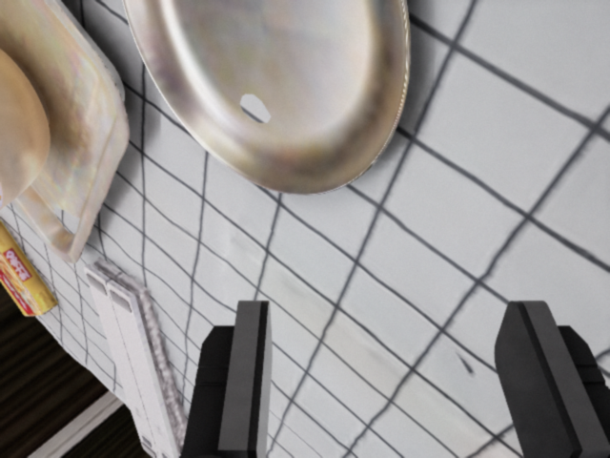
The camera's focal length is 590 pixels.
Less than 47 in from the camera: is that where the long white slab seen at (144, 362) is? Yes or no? Yes.
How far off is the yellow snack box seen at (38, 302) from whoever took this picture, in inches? 24.2 in.
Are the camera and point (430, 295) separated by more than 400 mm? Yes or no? No.
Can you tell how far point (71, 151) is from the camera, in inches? 15.6 in.
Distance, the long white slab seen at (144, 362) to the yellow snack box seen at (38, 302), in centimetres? 19.9 cm.
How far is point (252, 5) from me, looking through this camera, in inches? 8.8 in.
